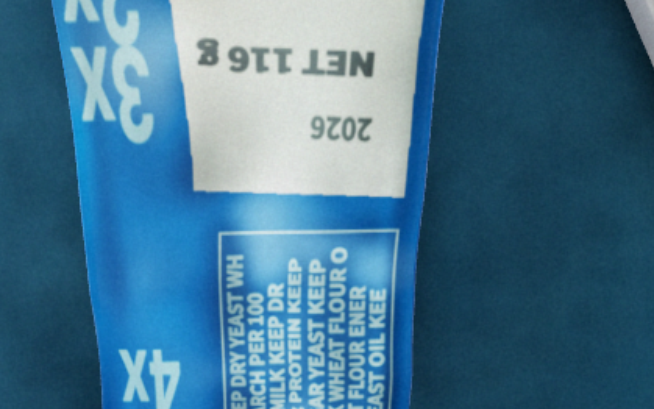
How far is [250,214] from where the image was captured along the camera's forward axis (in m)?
0.093

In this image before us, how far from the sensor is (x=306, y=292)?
9.7cm

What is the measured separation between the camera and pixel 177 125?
88 mm

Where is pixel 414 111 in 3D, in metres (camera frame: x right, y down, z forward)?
(0.012, -0.013, 0.091)

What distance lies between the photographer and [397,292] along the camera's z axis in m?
0.098

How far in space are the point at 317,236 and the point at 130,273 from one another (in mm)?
29

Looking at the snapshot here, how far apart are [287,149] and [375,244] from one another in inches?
0.76

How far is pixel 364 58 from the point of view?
0.289 ft

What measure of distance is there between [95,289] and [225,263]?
0.020m

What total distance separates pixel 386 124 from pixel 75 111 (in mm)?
43

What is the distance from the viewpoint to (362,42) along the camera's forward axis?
8.7cm

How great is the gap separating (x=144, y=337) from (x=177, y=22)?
4.7 centimetres

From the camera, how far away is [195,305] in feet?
0.317

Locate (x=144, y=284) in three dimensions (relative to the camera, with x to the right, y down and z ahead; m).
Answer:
(-0.028, 0.012, 0.095)

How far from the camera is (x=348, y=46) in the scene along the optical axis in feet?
0.286

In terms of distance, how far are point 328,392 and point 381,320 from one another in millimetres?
15

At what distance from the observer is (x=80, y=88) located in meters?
0.085

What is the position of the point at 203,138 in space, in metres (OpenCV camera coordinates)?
(-0.017, -0.009, 0.089)
